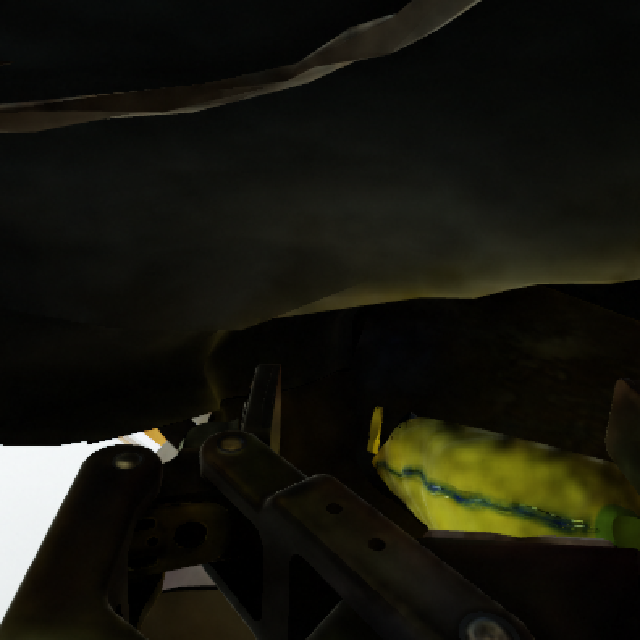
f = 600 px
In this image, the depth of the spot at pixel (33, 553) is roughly 45.1 cm.
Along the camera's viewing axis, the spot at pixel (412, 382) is 41.3 cm out.
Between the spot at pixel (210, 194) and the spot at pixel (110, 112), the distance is 5.6 cm.
